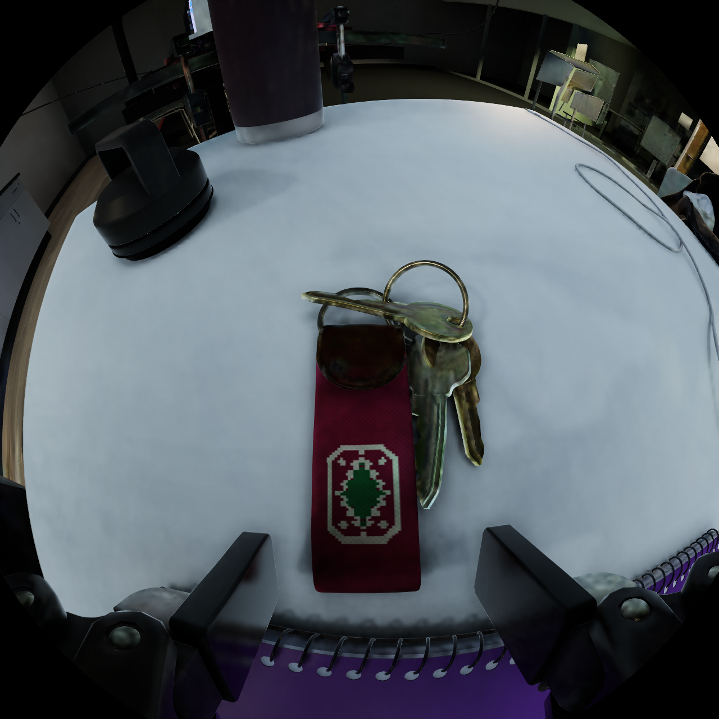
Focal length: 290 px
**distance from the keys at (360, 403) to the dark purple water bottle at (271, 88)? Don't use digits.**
two hundred forty-one millimetres

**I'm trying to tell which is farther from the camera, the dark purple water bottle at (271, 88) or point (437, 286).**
the dark purple water bottle at (271, 88)

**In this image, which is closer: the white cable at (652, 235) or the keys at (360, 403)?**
the keys

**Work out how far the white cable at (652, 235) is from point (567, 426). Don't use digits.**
two hundred fifty-one millimetres

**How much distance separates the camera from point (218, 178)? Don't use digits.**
one hundred sixty-five millimetres

